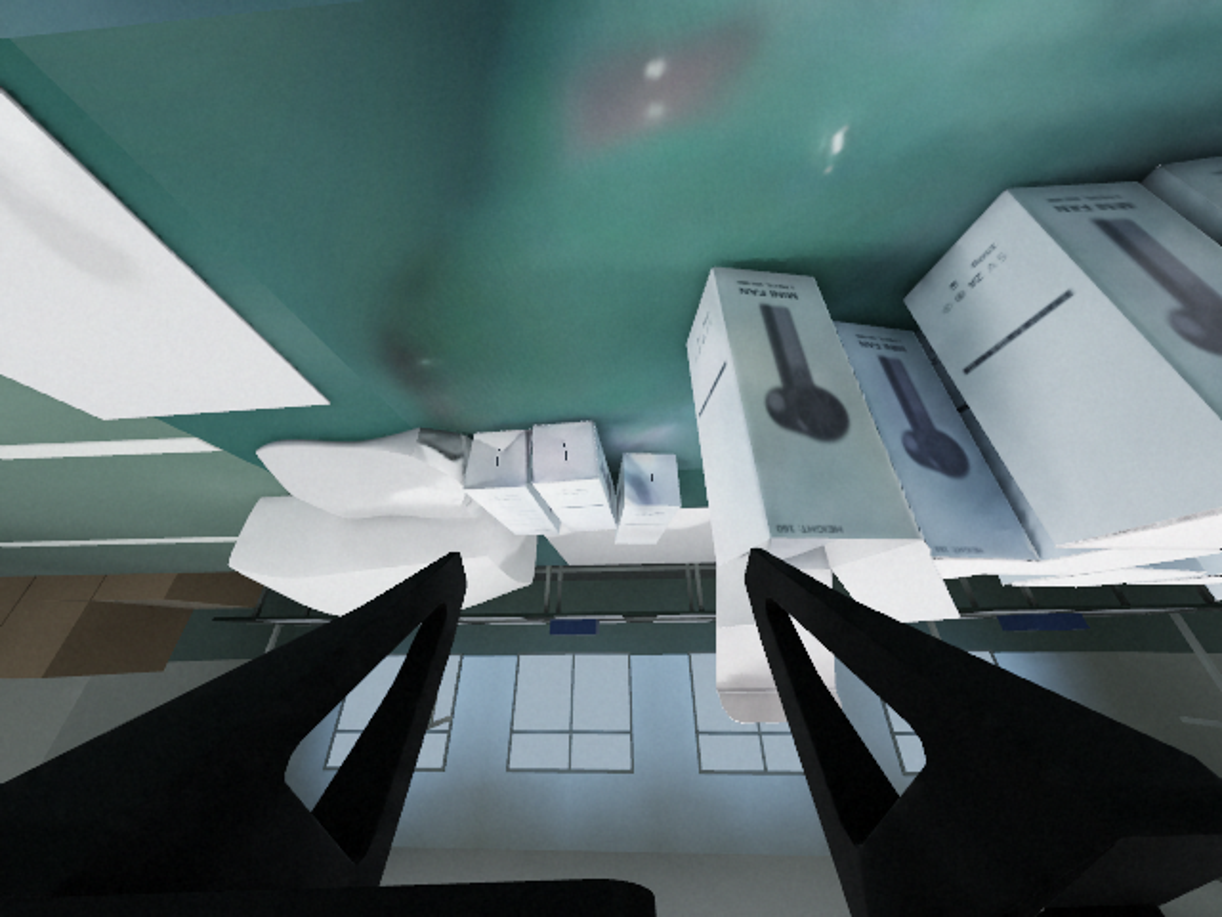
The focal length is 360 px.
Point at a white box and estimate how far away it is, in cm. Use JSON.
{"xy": [1137, 428], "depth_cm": 14.3}
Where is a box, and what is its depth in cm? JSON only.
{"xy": [568, 459], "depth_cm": 37.3}
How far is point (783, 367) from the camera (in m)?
0.197
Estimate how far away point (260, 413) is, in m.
0.375
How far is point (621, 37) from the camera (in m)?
0.145
